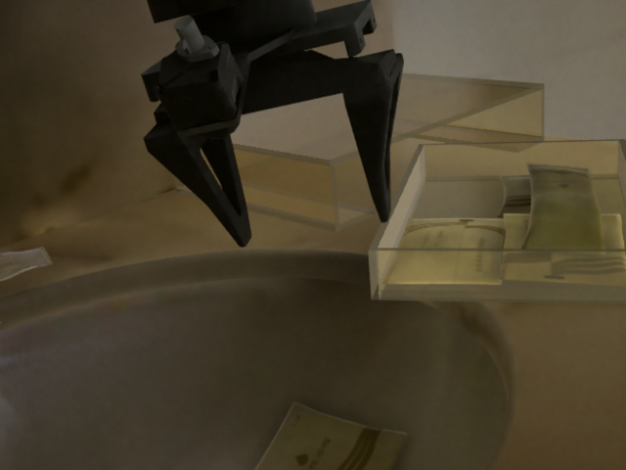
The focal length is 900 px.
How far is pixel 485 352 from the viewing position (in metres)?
0.50

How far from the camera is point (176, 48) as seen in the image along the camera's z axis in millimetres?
337

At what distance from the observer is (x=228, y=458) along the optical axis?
24.16 inches

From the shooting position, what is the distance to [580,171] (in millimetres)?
633

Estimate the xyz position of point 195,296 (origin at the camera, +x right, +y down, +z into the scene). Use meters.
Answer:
(-0.081, 0.042, 0.615)

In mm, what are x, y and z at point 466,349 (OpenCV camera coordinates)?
(89, 66, 519)

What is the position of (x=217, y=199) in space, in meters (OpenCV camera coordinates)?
(-0.047, -0.017, 0.439)

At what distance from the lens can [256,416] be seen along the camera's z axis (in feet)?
2.02

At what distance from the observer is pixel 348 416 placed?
0.59 meters

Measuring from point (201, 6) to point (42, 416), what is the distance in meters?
0.33

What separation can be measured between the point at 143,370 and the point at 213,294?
0.234 ft

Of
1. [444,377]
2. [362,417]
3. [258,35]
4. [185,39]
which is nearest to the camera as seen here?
[185,39]

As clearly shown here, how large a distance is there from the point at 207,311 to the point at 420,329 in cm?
15.1

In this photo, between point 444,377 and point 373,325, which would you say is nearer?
point 444,377

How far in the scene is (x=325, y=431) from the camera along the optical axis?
0.57m

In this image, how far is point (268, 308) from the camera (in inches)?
24.19

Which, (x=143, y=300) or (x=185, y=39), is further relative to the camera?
(x=143, y=300)

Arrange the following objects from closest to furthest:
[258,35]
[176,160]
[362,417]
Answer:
[258,35]
[176,160]
[362,417]

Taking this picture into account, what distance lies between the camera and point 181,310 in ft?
2.02

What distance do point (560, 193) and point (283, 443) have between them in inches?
9.53

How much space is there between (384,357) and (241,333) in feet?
0.34

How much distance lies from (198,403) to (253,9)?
1.053 ft

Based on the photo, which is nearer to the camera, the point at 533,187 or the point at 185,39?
the point at 185,39
